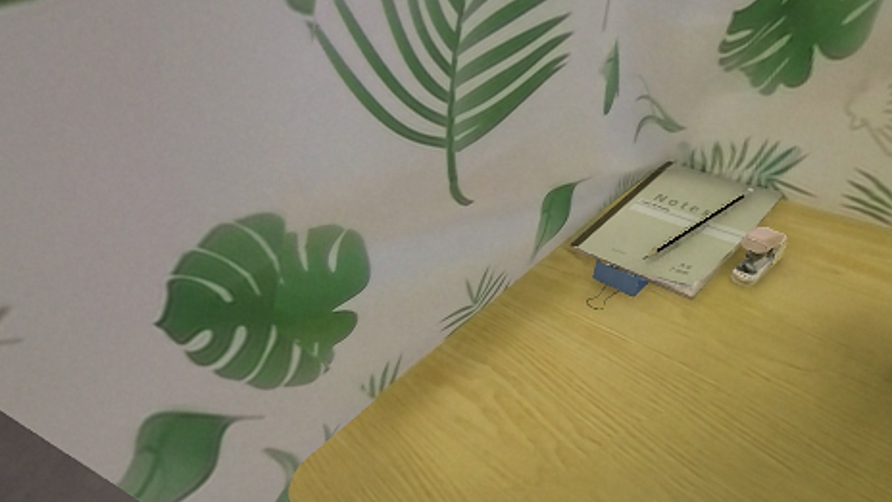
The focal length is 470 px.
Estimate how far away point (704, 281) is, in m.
0.483
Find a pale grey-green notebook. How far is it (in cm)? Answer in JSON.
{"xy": [646, 202], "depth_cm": 59.7}
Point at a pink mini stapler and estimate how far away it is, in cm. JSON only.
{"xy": [762, 251], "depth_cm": 45.3}
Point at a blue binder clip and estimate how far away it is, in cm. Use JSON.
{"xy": [618, 277], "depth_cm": 49.5}
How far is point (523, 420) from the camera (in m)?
0.405
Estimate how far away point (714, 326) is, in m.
0.447
